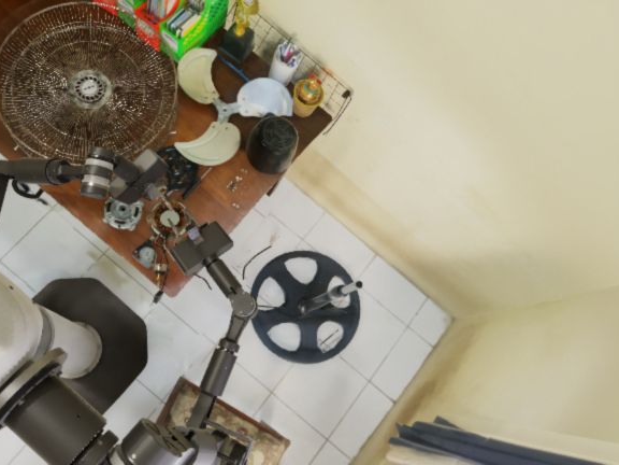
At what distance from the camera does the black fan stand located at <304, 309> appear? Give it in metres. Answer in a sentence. In camera coordinates, the black fan stand located at <304, 309> has a depth of 2.12 meters.
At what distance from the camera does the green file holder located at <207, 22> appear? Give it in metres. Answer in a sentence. In camera coordinates, the green file holder located at <207, 22> has a depth of 1.58 meters.
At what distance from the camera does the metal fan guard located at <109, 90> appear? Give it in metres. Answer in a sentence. In camera coordinates, the metal fan guard located at <109, 90> has a depth of 1.47 meters.
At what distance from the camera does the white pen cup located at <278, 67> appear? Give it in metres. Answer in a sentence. In camera coordinates, the white pen cup located at <278, 67> has a depth of 1.59 meters.
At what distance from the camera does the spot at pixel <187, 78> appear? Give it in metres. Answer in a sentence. In camera coordinates, the spot at pixel <187, 78> has a depth of 1.60 meters.
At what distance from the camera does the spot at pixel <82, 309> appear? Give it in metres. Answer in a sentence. In camera coordinates, the spot at pixel <82, 309> has a depth of 2.02 meters.
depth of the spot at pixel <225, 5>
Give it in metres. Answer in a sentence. The camera sees the spot at pixel <225, 5> at a depth of 1.60 meters.
